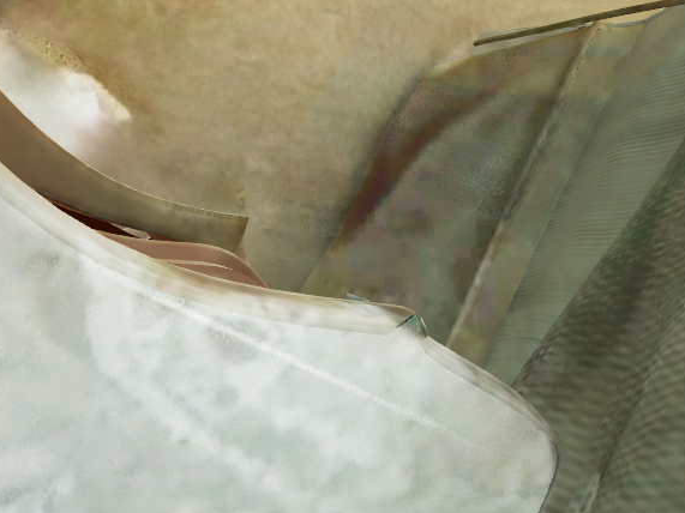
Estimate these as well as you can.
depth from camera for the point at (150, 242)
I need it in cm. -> 28.6 cm.
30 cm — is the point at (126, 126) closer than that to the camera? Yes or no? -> No.
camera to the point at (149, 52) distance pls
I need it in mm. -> 718 mm.
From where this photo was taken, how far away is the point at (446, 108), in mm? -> 749 mm.
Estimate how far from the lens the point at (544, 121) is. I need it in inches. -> 26.1 in.
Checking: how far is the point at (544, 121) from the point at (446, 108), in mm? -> 105 mm.
